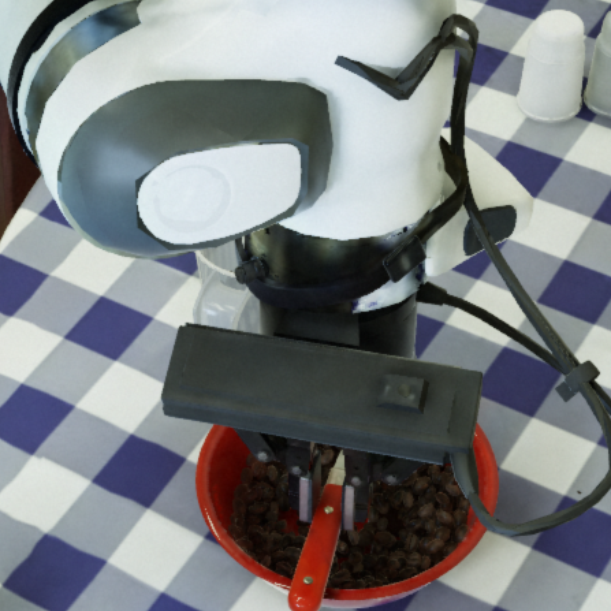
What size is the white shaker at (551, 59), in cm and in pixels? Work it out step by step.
Actual size ~ 7.7 cm
Opposite edges: (548, 122), (554, 9)
Apparent size = sqrt((554 - 548)**2 + (122 - 9)**2) = 113 px
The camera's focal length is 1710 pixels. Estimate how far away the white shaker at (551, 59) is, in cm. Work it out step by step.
Distance = focal length * actual size / apparent size = 1710 * 7.7 / 113 = 116.5 cm
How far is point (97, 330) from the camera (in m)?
1.09
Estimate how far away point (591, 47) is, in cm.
123.6
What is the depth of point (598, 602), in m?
0.93
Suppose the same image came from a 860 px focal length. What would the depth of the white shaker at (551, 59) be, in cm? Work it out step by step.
Distance = focal length * actual size / apparent size = 860 * 7.7 / 113 = 58.6 cm
